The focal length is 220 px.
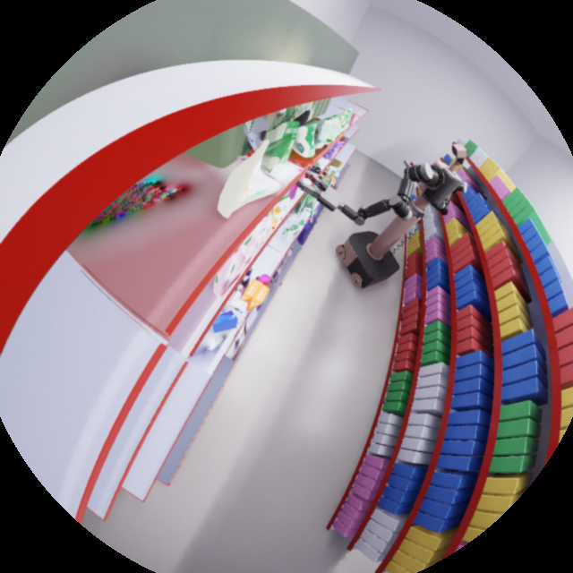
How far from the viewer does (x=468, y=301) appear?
113.6 centimetres

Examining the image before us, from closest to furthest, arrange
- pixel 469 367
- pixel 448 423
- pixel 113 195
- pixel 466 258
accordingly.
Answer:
pixel 113 195 < pixel 448 423 < pixel 469 367 < pixel 466 258

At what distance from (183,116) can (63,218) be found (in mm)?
138

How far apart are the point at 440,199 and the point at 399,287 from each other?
3.927ft

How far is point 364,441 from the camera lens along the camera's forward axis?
135.0 centimetres

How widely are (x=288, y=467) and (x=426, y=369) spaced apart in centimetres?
120.0

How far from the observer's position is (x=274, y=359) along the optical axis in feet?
4.912

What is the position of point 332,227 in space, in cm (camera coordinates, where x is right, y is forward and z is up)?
(50.4, 228.0, 64.2)

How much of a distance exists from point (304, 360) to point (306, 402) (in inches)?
12.58

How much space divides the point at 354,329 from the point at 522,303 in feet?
4.506

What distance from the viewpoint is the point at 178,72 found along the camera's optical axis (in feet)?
1.025

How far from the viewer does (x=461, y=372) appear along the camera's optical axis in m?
0.935

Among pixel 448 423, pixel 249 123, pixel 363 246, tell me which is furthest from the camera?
pixel 363 246

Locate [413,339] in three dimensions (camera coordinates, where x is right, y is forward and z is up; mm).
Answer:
(1096, 1619, -461)

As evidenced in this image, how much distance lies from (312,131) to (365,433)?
79.54 inches

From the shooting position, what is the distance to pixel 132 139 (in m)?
0.112

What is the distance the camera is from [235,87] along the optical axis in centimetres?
27.3

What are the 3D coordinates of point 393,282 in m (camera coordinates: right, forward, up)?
(1.172, 2.181, 0.044)

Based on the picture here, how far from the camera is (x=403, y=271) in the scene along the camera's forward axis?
7.390 ft

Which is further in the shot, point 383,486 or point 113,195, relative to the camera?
point 383,486

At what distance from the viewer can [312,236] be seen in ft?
6.984

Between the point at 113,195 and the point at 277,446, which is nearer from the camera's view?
the point at 113,195

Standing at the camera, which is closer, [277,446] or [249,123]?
[249,123]
